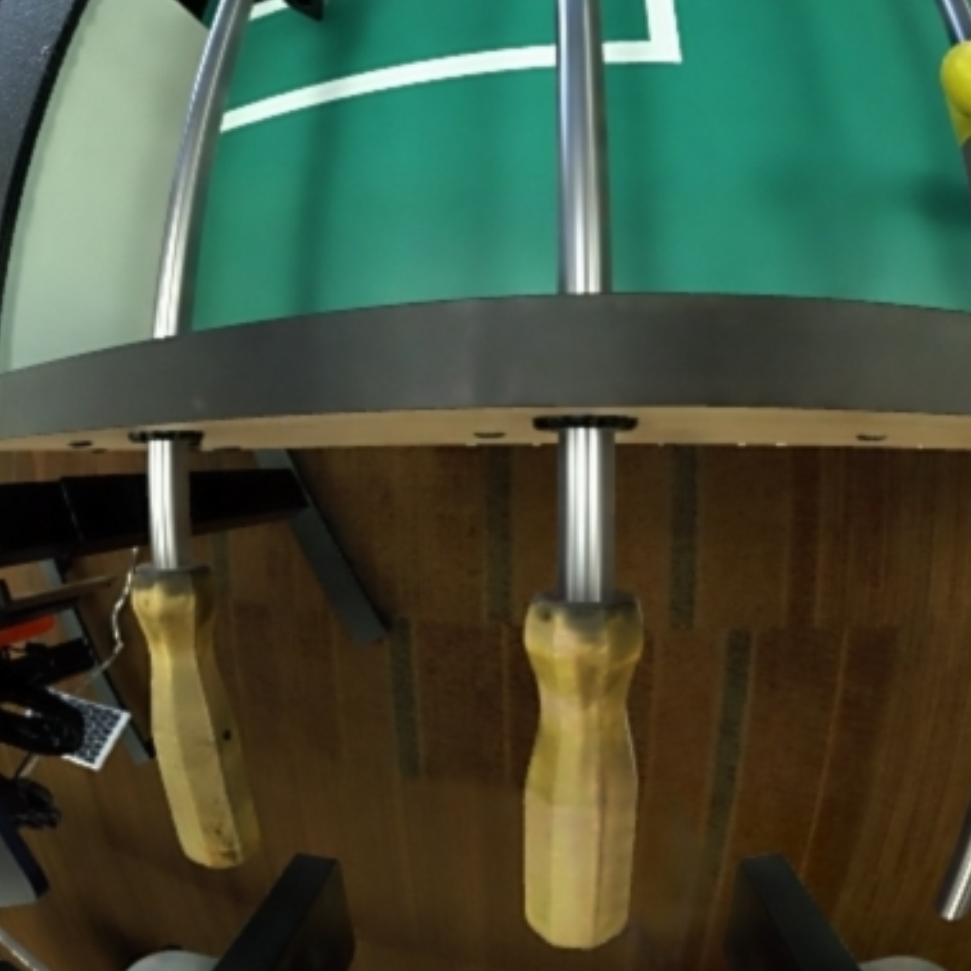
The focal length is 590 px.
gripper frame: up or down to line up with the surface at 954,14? Up.
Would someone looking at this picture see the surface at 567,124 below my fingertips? No.
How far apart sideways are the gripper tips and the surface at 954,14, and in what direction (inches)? Right by 6.0 inches.
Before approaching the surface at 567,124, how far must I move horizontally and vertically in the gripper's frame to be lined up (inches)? Right by 0.3 inches, then up by 6.9 inches.
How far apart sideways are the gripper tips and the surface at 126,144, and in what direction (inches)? Left by 8.6 inches.
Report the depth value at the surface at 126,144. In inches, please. 8.5 inches.
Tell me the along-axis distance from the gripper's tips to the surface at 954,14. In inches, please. 1.7 inches.
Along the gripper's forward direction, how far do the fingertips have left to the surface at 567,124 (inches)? 2.6 inches.
